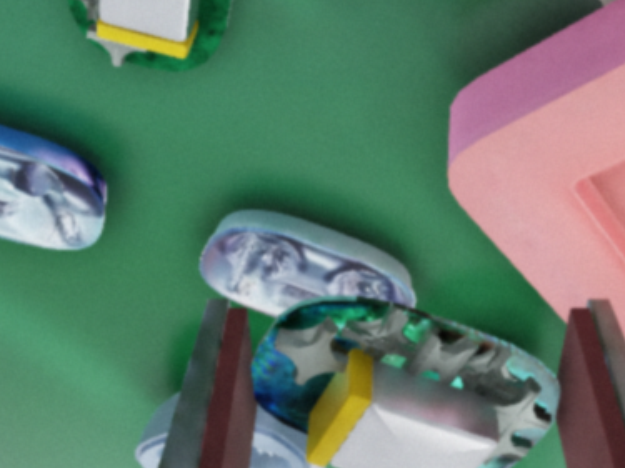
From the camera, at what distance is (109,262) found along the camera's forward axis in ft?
0.858

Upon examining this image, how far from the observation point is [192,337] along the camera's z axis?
28.4 centimetres

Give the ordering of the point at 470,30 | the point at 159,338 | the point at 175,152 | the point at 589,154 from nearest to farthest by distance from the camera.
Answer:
the point at 589,154
the point at 470,30
the point at 175,152
the point at 159,338

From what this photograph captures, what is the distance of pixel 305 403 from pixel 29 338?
0.173 m

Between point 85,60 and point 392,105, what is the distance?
0.072 m

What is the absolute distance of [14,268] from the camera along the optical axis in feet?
0.886

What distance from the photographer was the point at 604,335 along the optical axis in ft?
0.434

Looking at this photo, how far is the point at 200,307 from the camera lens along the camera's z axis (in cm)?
27.2

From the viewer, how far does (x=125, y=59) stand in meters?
0.202

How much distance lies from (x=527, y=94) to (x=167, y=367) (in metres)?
0.178

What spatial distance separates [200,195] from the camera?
235 mm

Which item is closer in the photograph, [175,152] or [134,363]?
[175,152]

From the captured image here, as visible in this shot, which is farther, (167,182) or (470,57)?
(167,182)

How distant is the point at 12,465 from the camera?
37.1 centimetres

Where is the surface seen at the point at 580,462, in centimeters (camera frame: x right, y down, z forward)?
(4.1, 3.5, 13.2)

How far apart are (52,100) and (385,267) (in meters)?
0.094

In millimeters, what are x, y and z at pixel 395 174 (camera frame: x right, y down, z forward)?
(21, -15, 219)
